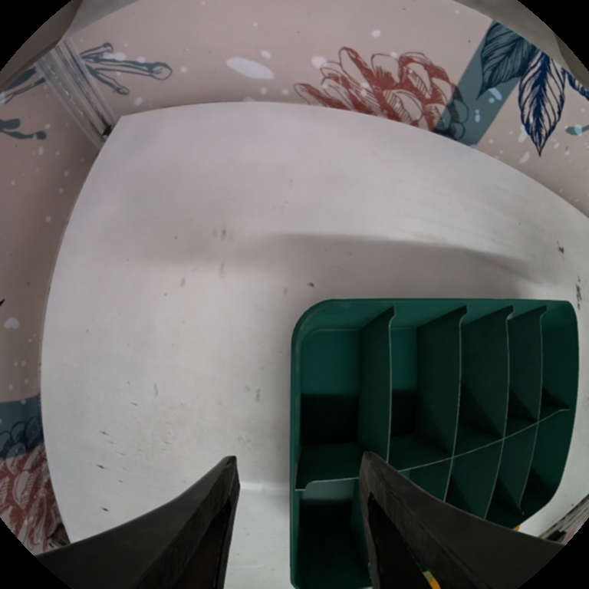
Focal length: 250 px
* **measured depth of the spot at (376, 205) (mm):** 253
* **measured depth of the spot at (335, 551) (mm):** 145
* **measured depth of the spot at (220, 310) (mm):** 223
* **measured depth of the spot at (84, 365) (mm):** 203
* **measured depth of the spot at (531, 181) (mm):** 292
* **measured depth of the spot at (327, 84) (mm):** 261
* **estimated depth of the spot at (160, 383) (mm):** 206
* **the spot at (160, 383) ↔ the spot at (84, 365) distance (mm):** 102
